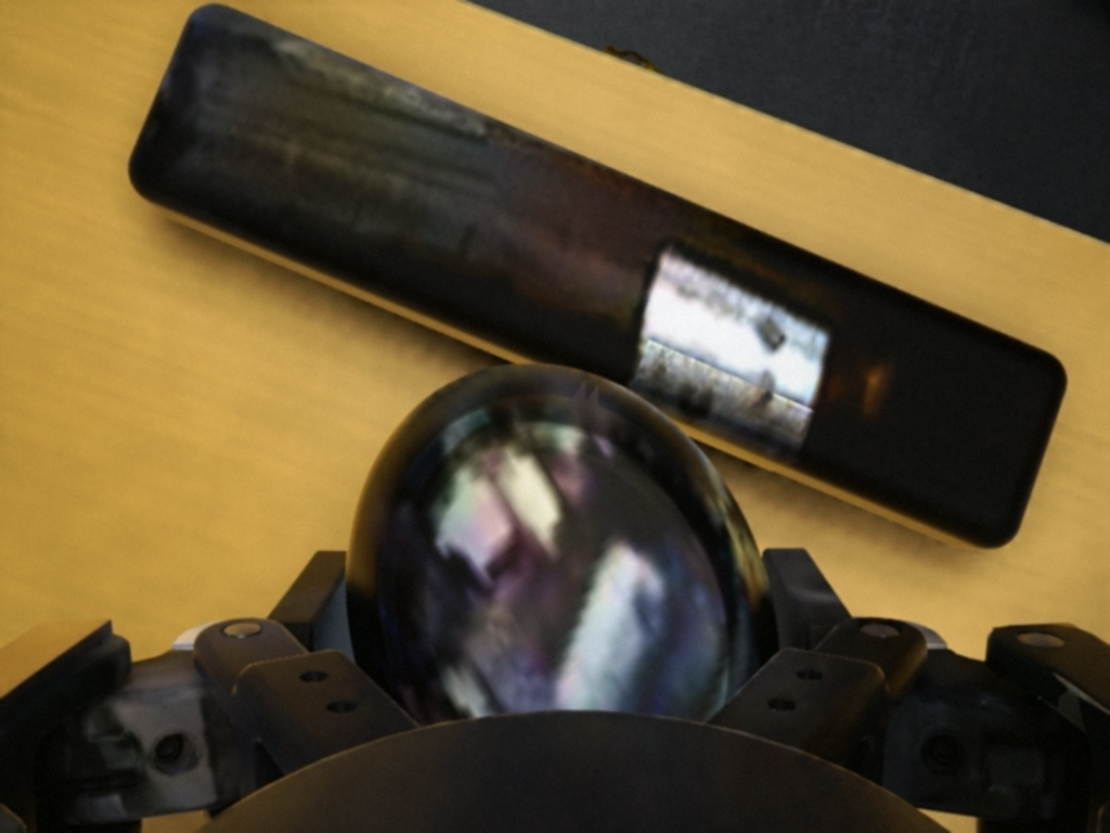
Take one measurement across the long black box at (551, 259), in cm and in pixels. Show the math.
True size ≈ 19.5 cm
Edges: (156, 94), (1041, 465)
Apparent size = sqrt((1041 - 156)^2 + (465 - 94)^2) = 960 px
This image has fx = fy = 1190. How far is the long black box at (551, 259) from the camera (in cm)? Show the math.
Depth = focal length * true size / apparent size = 1190 * 19.5 / 960 = 24.2 cm
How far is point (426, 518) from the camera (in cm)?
16.0
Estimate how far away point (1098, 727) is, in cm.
12.6
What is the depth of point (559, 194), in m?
0.24
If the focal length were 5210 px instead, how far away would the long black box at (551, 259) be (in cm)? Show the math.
Depth = focal length * true size / apparent size = 5210 * 19.5 / 960 = 105.8 cm
